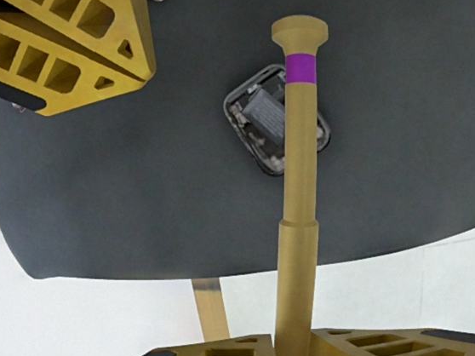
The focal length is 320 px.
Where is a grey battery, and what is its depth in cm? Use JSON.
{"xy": [268, 124], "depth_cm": 14.1}
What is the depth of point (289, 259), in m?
0.071
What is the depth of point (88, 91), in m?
0.099
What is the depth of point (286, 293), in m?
0.071
